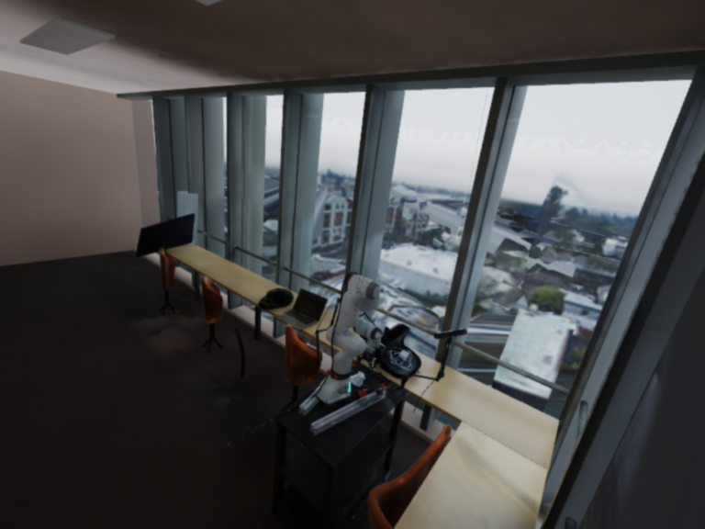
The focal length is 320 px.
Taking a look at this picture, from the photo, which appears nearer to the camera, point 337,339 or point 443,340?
point 337,339

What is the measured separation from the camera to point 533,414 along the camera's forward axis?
6.544ft

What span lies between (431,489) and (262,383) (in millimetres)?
2029

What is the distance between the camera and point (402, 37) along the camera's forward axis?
1617mm

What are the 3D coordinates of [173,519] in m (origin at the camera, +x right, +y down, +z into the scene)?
(-1.055, 1.505, 1.876)

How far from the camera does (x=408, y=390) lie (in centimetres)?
205.9

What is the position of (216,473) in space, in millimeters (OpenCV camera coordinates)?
(-931, 1426, 2167)

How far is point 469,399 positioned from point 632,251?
1.239 metres

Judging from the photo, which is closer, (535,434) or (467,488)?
(467,488)

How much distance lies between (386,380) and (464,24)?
1990 millimetres

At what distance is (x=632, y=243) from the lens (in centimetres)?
162.8

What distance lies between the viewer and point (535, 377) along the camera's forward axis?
6.839 feet

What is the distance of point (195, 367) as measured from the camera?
124.45 inches

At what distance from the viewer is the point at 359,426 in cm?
173.4

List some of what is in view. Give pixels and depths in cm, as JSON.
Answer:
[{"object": "laptop", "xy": [307, 305], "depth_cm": 289.0}]

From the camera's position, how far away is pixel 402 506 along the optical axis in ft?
5.132

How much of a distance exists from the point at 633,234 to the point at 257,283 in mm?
3105

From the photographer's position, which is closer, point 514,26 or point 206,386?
point 514,26
